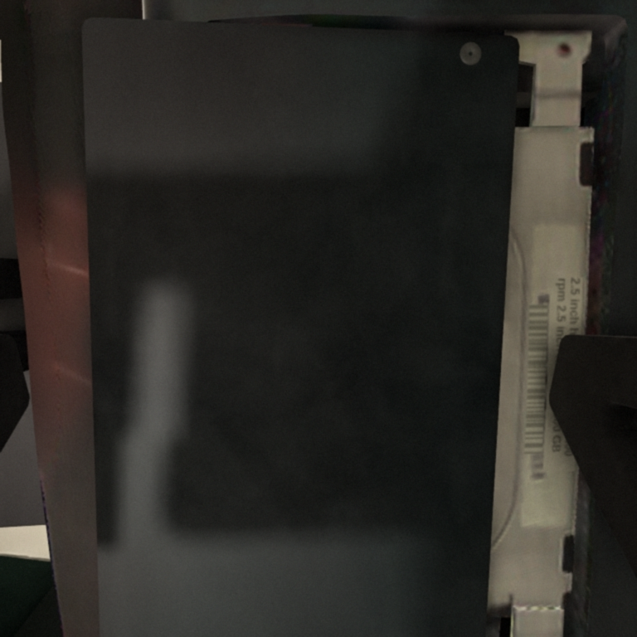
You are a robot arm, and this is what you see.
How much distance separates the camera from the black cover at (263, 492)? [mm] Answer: Approximately 88mm.
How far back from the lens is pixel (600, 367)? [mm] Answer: Approximately 70mm.
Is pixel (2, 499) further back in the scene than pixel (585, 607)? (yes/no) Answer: Yes.
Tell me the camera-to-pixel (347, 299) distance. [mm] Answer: Approximately 85mm.
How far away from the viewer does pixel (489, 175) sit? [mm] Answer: Approximately 84mm.
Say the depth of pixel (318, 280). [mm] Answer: Approximately 85mm.
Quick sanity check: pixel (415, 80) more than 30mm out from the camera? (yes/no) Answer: Yes.
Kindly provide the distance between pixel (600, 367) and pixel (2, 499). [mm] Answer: Approximately 788mm.
